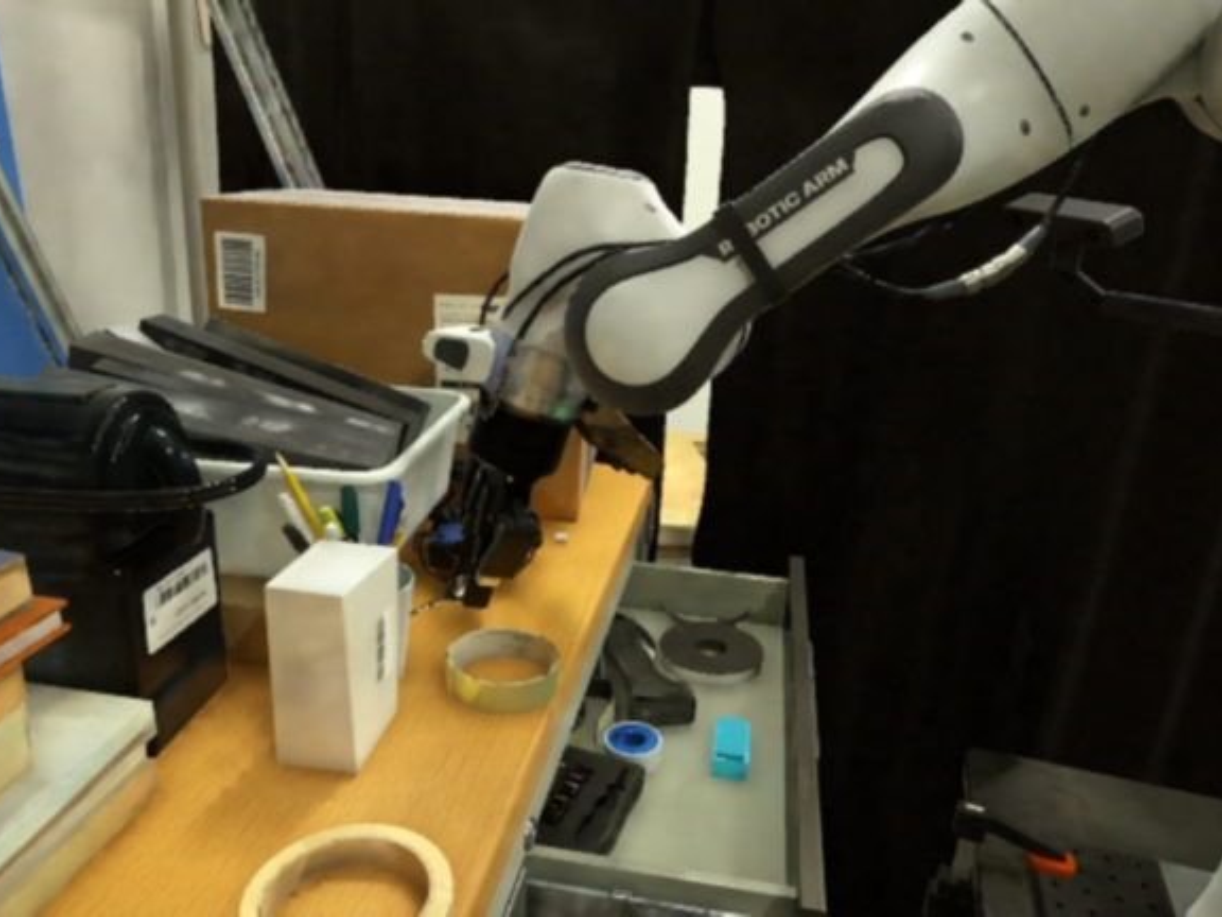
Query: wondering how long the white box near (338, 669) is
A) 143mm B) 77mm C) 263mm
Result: A
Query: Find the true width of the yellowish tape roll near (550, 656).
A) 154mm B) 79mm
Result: B
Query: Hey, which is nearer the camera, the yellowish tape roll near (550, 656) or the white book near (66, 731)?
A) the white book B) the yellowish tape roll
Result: A
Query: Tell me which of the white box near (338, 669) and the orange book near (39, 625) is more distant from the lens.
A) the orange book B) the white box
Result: B
